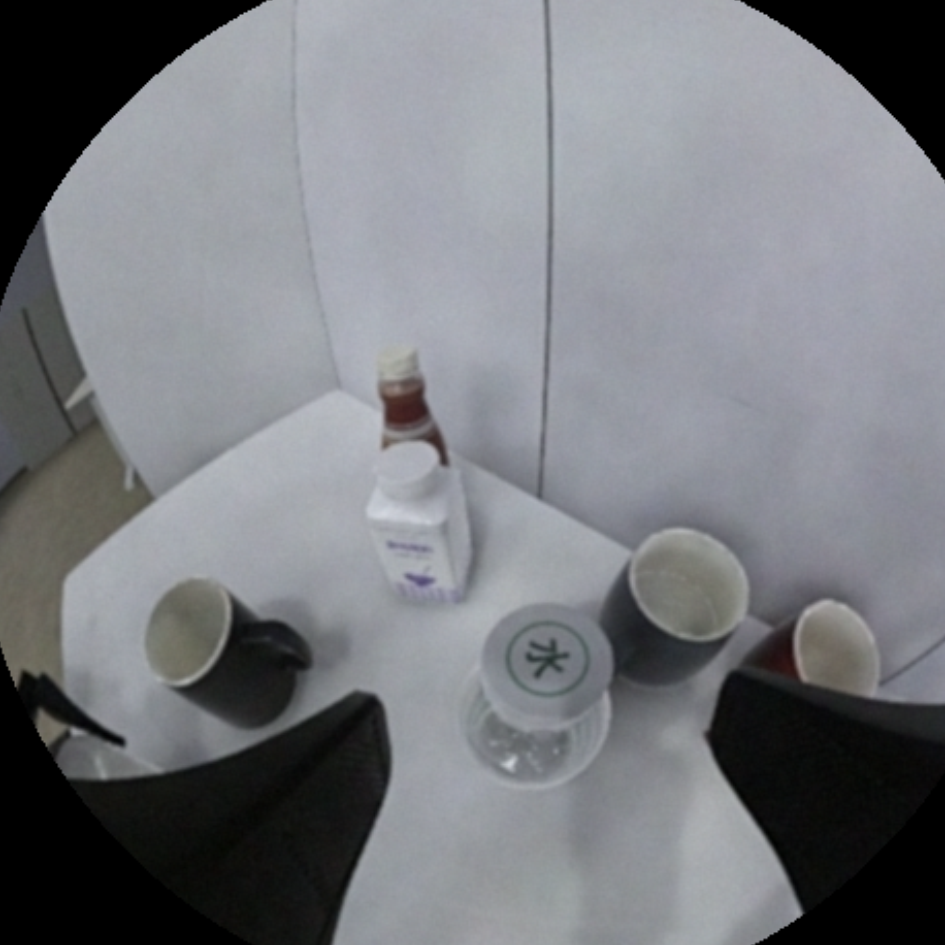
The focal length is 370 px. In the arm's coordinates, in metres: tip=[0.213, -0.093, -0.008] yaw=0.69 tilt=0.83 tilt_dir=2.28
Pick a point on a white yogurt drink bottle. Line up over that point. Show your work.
White yogurt drink bottle: pixel (413, 529)
Where the gripper would land: (550, 746)
Gap right in the image ≈ -0.069 m
Gap up in the image ≈ 0.130 m
Image right, in the arm's axes = (cos(yaw), sin(yaw)) = (cos(0.69), sin(0.69)) = (0.771, 0.637)
Image up, in the arm's axes = (-sin(yaw), cos(yaw)) = (-0.637, 0.771)
Move = gap right × image right + gap up × image up = -0.069 × (0.771, 0.637) + 0.130 × (-0.637, 0.771) = (-0.136, 0.056) m
New position = tip + move = (0.213, -0.093) + (-0.136, 0.056) = (0.077, -0.037) m
Length of the move = √((-0.136)² + 0.056²) = 0.147 m
Lined up to begin with (within 0.02 m)? 0.147 ≥ 0.02, so no
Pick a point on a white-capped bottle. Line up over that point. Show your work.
White-capped bottle: pixel (401, 364)
Where the gripper would land: (550, 746)
Gap right in the image ≈ -0.084 m
Gap up in the image ≈ 0.217 m
Image right, in the arm's axes = (cos(yaw), sin(yaw)) = (cos(0.69), sin(0.69)) = (0.771, 0.637)
Image up, in the arm's axes = (-sin(yaw), cos(yaw)) = (-0.637, 0.771)
Move = gap right × image right + gap up × image up = -0.084 × (0.771, 0.637) + 0.217 × (-0.637, 0.771) = (-0.203, 0.114) m
New position = tip + move = (0.213, -0.093) + (-0.203, 0.114) = (0.010, 0.021) m
Length of the move = √((-0.203)² + 0.114²) = 0.233 m
Lined up to begin with (within 0.02 m)? 0.233 ≥ 0.02, so no
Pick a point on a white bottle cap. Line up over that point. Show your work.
White bottle cap: pixel (413, 475)
Where the gripper would land: (550, 746)
Gap right in the image ≈ -0.065 m
Gap up in the image ≈ 0.142 m
Image right, in the arm's axes = (cos(yaw), sin(yaw)) = (cos(0.69), sin(0.69)) = (0.771, 0.637)
Image up, in the arm's axes = (-sin(yaw), cos(yaw)) = (-0.637, 0.771)
Move = gap right × image right + gap up × image up = -0.065 × (0.771, 0.637) + 0.142 × (-0.637, 0.771) = (-0.141, 0.068) m
New position = tip + move = (0.213, -0.093) + (-0.141, 0.068) = (0.072, -0.025) m
Length of the move = √((-0.141)² + 0.068²) = 0.157 m
Lined up to begin with (within 0.02 m)? 0.157 ≥ 0.02, so no
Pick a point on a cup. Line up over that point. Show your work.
Cup: pixel (248, 683)
Where the gripper would land: (550, 746)
Gap right in the image ≈ -0.174 m
Gap up in the image ≈ 0.025 m
Image right, in the arm's axes = (cos(yaw), sin(yaw)) = (cos(0.69), sin(0.69)) = (0.771, 0.637)
Image up, in the arm's axes = (-sin(yaw), cos(yaw)) = (-0.637, 0.771)
Move = gap right × image right + gap up × image up = -0.174 × (0.771, 0.637) + 0.025 × (-0.637, 0.771) = (-0.150, -0.092) m
New position = tip + move = (0.213, -0.093) + (-0.150, -0.092) = (0.063, -0.185) m
Length of the move = √((-0.150)² + (-0.092)²) = 0.176 m
Lined up to begin with (within 0.02 m)? 0.176 ≥ 0.02, so no
